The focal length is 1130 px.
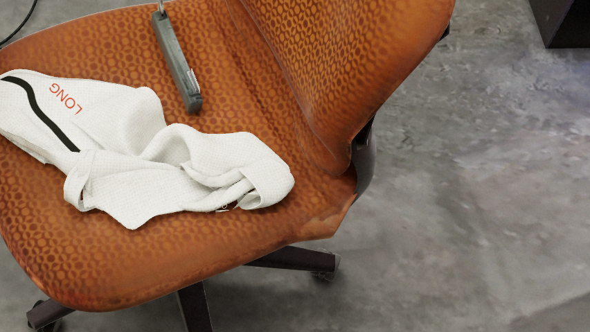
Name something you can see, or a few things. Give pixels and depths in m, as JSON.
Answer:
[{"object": "grey-green bar", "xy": [161, 24], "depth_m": 1.804}, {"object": "white cloth", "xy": [124, 137], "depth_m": 1.682}]

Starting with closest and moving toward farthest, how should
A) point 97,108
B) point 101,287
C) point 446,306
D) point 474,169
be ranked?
point 101,287
point 97,108
point 446,306
point 474,169

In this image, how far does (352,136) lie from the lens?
1.555 metres

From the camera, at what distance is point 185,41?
185.3 centimetres

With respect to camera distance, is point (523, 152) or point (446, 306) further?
point (523, 152)

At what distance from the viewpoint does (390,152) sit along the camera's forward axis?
7.905ft

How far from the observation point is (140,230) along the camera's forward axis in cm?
162.5

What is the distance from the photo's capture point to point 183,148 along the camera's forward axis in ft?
5.596

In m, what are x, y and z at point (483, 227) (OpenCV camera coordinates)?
(0.388, 0.127, 2.341)

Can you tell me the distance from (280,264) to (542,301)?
54.7cm

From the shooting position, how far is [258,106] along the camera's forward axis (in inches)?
71.05

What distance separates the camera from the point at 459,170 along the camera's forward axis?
241.2cm

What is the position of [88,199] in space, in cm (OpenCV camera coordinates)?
(-30.0, 4.9, 162.8)

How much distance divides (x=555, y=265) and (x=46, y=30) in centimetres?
114.3

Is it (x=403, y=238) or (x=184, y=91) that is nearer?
(x=184, y=91)

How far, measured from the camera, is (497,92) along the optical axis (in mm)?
2553

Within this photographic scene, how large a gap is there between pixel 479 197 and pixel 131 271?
1.008 m

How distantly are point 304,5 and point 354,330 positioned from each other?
77.6 centimetres
